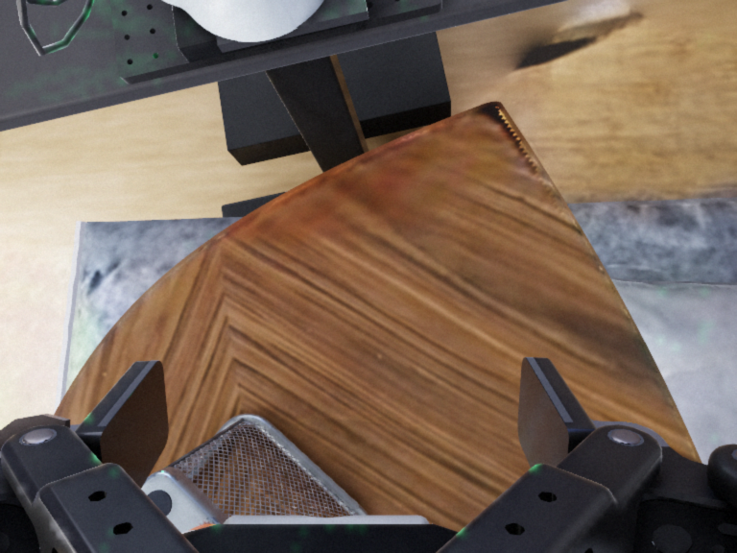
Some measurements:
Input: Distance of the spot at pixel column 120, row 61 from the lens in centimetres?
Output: 61.6cm.
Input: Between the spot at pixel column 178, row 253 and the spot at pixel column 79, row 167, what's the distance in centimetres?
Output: 75.6cm.
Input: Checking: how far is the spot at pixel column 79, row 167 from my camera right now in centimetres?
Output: 153.8cm.
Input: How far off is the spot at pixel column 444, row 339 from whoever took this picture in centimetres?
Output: 34.5cm.
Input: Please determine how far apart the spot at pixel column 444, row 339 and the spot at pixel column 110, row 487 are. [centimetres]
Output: 26.5cm.
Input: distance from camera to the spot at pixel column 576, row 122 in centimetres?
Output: 141.3cm.
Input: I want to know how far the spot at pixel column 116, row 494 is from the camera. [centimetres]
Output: 8.9cm.
